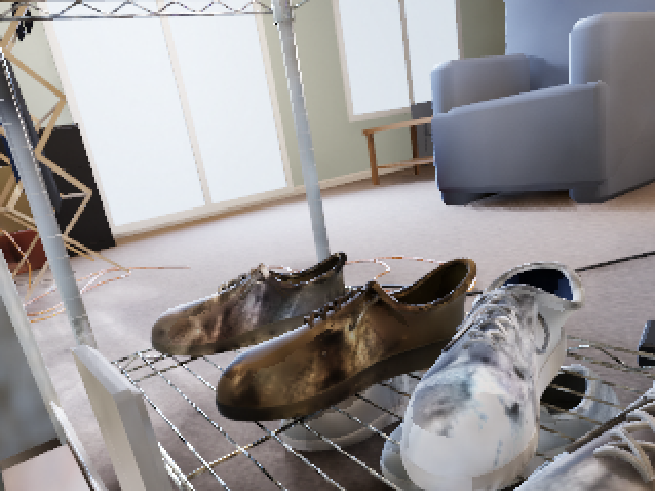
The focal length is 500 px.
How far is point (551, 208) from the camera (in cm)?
192.5
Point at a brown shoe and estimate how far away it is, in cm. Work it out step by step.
Position in the image: (276, 379)
Endpoints: (216, 396), (465, 297)
Span in the image = √((465 − 216)² + (396 − 297)²) = 268 px
Actual span ≈ 25.2 cm
Distance = focal length × actual span ÷ span in the image = 500 × 25.2 ÷ 268 = 47.0 cm
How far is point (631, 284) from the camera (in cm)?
104.2
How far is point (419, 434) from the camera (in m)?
0.323
